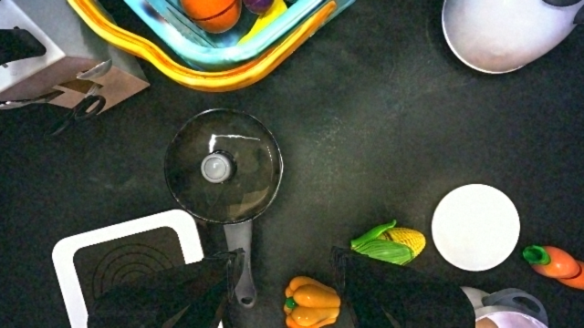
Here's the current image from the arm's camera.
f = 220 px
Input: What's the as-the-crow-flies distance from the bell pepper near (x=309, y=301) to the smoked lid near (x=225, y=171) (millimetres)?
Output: Looks like 155 millimetres.
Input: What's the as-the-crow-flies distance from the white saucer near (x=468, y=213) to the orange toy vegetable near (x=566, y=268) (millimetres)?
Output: Looks like 98 millimetres.
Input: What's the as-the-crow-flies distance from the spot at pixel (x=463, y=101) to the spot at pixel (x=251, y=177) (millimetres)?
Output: Looks like 263 millimetres.
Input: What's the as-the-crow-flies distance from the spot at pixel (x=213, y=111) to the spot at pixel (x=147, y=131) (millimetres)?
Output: Looks like 102 millimetres.
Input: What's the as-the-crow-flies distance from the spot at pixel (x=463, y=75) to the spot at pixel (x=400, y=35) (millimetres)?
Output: Looks like 88 millimetres.
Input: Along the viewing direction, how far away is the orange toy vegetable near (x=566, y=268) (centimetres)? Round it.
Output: 23 centimetres, roughly.
